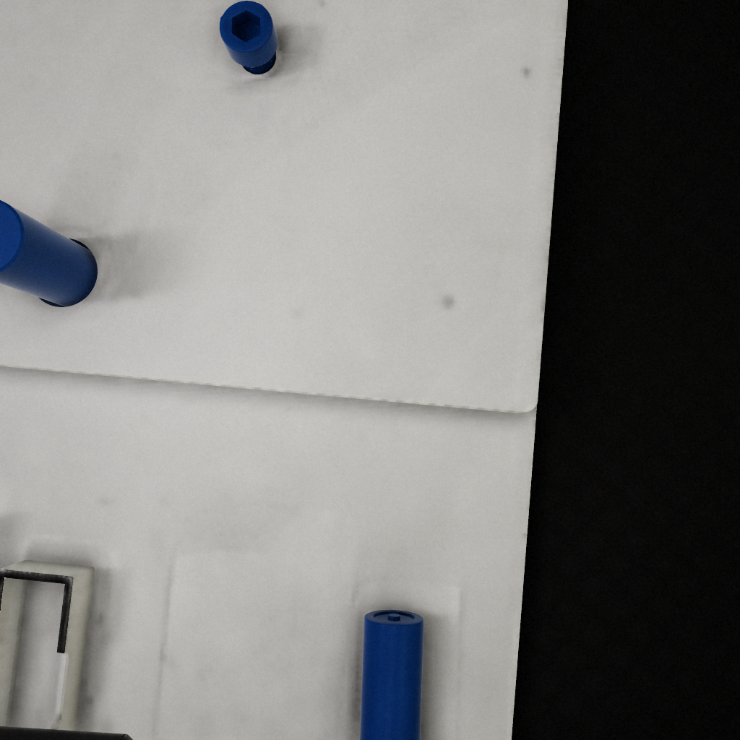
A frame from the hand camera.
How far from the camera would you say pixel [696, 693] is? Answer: roughly 19.3 cm
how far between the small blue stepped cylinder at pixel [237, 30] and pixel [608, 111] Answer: roughly 10.1 cm
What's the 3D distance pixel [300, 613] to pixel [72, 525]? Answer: roughly 6.4 cm
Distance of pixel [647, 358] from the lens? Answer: roughly 20.0 cm
